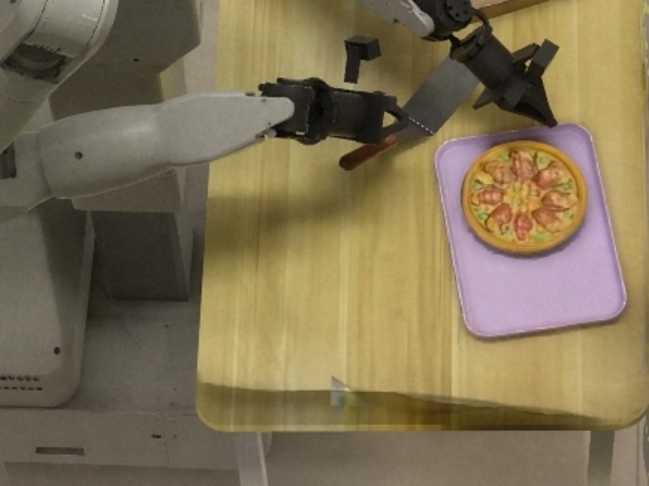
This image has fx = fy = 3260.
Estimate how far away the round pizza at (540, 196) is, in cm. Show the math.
Actual span ≈ 17.1 cm
Opposite edges: (460, 196), (587, 196)
Apparent span = 587 − 460 = 127 px
Distance = focal length × actual span / apparent span = 3260 × 17.1 / 127 = 438.9 cm
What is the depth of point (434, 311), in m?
4.33
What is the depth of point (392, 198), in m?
4.41
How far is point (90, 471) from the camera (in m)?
5.03
